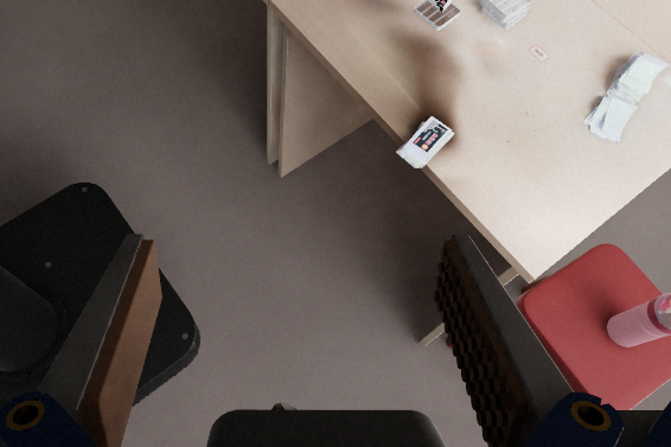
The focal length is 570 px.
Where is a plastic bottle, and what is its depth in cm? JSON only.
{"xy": [639, 321], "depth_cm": 104.2}
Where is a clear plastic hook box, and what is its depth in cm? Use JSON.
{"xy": [433, 14], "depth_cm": 109.1}
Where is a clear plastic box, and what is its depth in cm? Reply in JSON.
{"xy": [511, 4], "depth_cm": 106.7}
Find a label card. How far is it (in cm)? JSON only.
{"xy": [426, 134], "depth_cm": 96.2}
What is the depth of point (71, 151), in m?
1.806
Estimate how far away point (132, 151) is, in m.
1.810
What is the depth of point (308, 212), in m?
1.731
